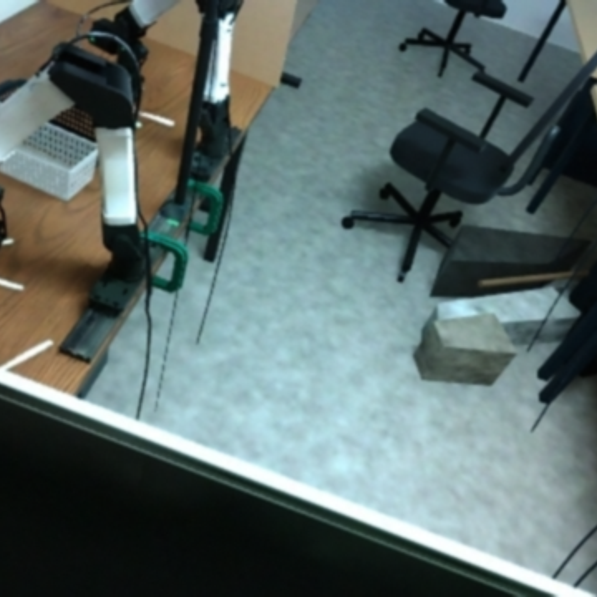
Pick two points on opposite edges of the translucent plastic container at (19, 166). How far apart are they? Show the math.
Actual span ≈ 14.8 cm
Edge pixels: (38, 188), (64, 129)
Span in the image = sqrt((64 - 38)^2 + (188 - 129)^2) = 64 px
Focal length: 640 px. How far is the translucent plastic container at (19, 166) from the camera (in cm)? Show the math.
Depth = focal length * actual span / span in the image = 640 * 14.8 / 64 = 148.0 cm
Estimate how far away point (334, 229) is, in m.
2.84
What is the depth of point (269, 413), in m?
2.05
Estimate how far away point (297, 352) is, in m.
2.27
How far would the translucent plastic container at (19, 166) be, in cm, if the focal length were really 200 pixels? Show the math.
Depth = focal length * actual span / span in the image = 200 * 14.8 / 64 = 46.2 cm
